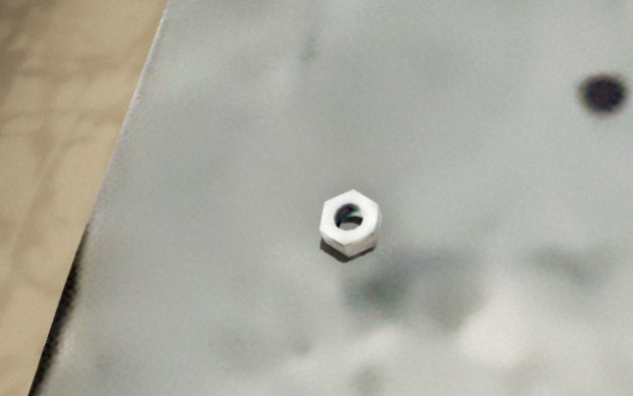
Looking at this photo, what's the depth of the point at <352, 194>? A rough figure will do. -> ~30 cm.
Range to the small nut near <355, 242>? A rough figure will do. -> ~29 cm.
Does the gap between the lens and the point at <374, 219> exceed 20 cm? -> Yes.
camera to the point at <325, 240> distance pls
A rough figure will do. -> ~30 cm.
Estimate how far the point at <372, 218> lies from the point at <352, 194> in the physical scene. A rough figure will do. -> ~1 cm.
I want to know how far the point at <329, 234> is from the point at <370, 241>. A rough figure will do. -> ~1 cm.
